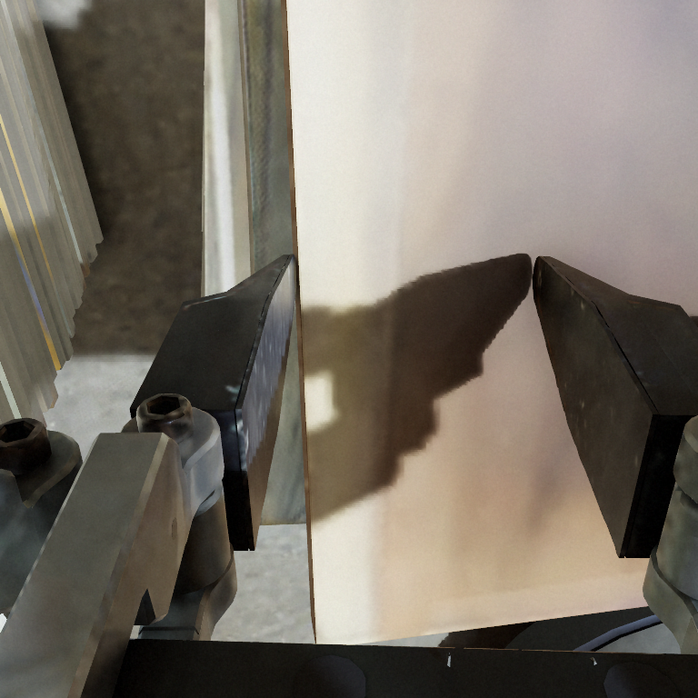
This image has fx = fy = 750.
In terms of distance to the camera, which is greater: the surface at (74, 290) or the surface at (151, 75)?

The surface at (151, 75).

what depth is the surface at (28, 172) at
I need it in inches.

Approx. 12.8 in.

Camera-to-surface at (616, 44) range? I need it in inches.

Approx. 4.9 in.

What distance separates the surface at (380, 175) from the camera? I need it in inches.

Approx. 5.0 in.

In this picture, how far from the camera is the surface at (71, 148)? I need it in inches.

Approx. 16.8 in.

From this vantage point, how far off is the surface at (602, 108)? I need it in inches.

Approx. 5.0 in.

